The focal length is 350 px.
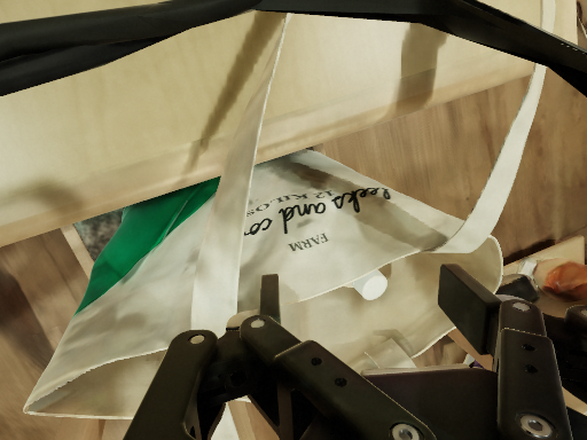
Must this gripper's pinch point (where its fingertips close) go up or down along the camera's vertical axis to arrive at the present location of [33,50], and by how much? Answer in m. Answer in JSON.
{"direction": "up", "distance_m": 0.058}

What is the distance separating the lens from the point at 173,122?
0.772ft

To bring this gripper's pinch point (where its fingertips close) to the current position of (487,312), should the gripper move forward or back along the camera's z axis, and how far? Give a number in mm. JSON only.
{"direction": "back", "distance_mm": 45}

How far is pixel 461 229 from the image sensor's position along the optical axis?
23.6 cm

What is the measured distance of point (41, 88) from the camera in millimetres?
212

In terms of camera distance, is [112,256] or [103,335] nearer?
[103,335]

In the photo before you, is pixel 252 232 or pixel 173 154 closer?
pixel 173 154

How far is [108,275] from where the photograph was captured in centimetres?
32.9

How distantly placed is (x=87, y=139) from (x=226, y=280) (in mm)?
133

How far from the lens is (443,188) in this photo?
1211 mm

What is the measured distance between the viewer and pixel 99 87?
22.0 cm

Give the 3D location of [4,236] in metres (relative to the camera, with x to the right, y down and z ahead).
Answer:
(-0.188, 0.011, 0.227)

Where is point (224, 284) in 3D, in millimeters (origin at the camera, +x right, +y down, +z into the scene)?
(-38, 35, 191)

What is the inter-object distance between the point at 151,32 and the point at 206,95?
0.600ft

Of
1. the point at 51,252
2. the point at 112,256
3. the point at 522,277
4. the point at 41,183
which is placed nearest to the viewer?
the point at 41,183

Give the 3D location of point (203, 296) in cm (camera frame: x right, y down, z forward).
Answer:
(-5.1, 4.3, 19.8)

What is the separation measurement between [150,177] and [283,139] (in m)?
0.097

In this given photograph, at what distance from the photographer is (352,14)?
0.066 metres

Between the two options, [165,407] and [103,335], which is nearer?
[165,407]

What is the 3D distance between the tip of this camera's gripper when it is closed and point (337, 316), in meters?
0.218

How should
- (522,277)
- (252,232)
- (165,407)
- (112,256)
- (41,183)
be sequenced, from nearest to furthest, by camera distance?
(165,407), (41,183), (252,232), (112,256), (522,277)

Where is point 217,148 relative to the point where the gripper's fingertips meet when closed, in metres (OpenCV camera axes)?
(-0.084, -0.080, 0.077)

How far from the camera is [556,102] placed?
49.27 inches

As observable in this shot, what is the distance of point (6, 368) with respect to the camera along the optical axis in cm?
97.6

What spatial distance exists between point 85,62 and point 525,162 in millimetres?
1514

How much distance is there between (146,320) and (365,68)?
0.243m

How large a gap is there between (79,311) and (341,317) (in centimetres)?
24.5
